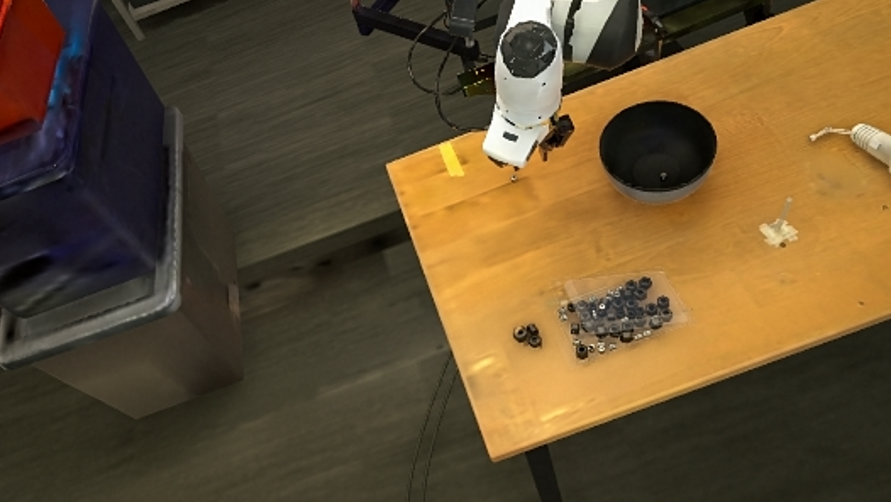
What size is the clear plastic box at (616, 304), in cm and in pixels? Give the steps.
Actual size: about 18.9 cm
Endpoints: (550, 328), (672, 284)
Apparent size = sqrt((672 - 550)^2 + (328 - 284)^2) = 130 px
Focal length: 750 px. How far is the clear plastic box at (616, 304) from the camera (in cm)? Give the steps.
Depth = focal length * actual size / apparent size = 750 * 18.9 / 130 = 109.0 cm
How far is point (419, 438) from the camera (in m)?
1.863
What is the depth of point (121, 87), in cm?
179.6
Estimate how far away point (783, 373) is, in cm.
174.3
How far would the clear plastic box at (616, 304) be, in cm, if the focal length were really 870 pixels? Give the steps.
Depth = focal length * actual size / apparent size = 870 * 18.9 / 130 = 126.5 cm
